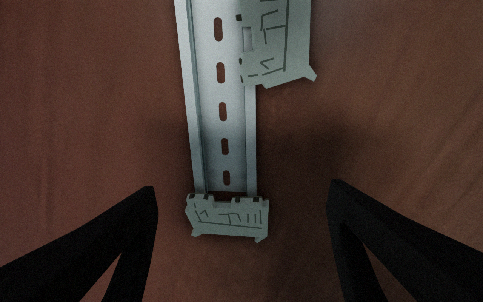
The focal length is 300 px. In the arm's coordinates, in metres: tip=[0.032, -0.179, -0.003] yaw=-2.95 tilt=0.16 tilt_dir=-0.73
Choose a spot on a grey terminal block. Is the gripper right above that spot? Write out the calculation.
Grey terminal block: pixel (226, 216)
Where the gripper would land: (251, 138)
Offset right in the picture ≈ -0.013 m
Offset up in the picture ≈ -0.046 m
Picture right, in the arm's axes = (cos(yaw), sin(yaw)) = (cos(-2.95), sin(-2.95)) = (-0.982, -0.190)
Picture up, in the arm's axes = (-sin(yaw), cos(yaw)) = (0.190, -0.982)
Move = offset right × picture right + offset up × picture up = -0.013 × (-0.982, -0.190) + (-0.046) × (0.190, -0.982) = (0.004, 0.048) m
Target = tip + move = (0.032, -0.179) + (0.004, 0.048) = (0.036, -0.131) m
Length of the move = √(0.004² + 0.048²) = 0.048 m
Lined up (within 0.02 m)? 0.048 ≥ 0.02, so no
